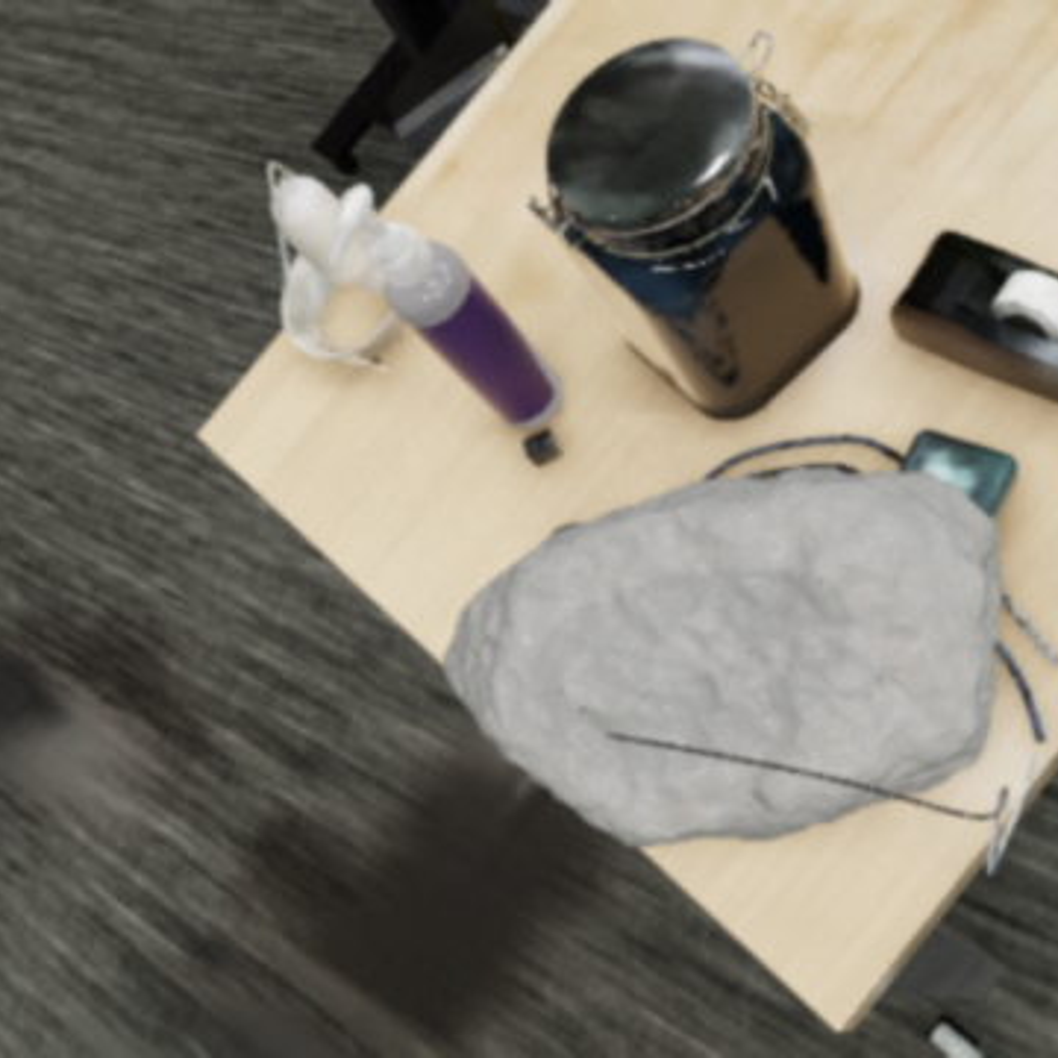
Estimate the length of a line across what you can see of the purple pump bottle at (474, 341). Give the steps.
True size ~ 4.5 cm
Endpoints: (446, 367), (505, 313)
Size in pixels = sqrt((505 - 446)**2 + (367 - 313)**2) = 80 px
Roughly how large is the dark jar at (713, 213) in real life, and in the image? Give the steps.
True size ~ 20.2 cm
Endpoints: (608, 61), (813, 358)
Size in pixels = sqrt((813 - 608)**2 + (358 - 61)**2) = 361 px
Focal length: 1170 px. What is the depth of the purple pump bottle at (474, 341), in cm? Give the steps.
Distance = focal length * true size / size in pixels = 1170 * 4.5 / 80 = 65.8 cm
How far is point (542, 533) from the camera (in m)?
0.711
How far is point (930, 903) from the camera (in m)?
0.553
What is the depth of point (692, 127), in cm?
54.6
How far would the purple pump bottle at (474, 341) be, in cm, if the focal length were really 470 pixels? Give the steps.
Distance = focal length * true size / size in pixels = 470 * 4.5 / 80 = 26.4 cm
